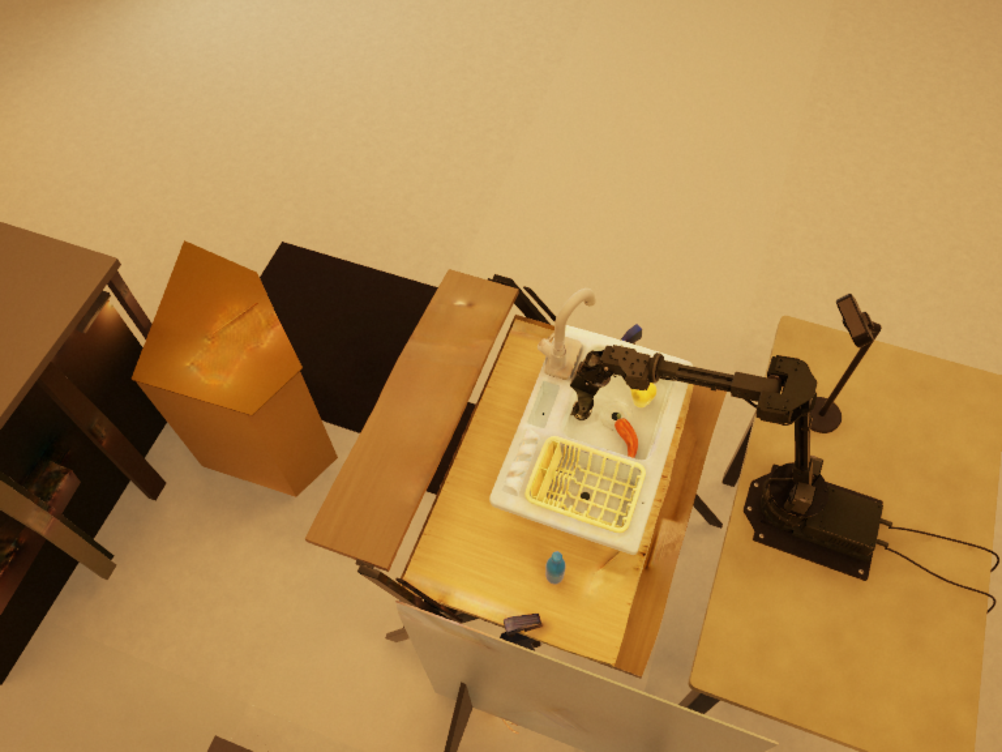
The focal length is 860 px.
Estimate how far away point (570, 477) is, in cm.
149.0
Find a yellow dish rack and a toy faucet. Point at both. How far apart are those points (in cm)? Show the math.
Yellow dish rack: at (553, 456), depth ≈ 149.4 cm
Toy faucet: at (556, 362), depth ≈ 155.5 cm
Offset across the image ≈ 16.5 cm
Depth offset = 155.5 − 149.4 = 6.1 cm
Total distance = √(offset across the image² + depth offset²) = √(16.5² + 6.1²) = 17.6 cm
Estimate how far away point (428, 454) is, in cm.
151.1
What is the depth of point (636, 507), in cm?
145.1
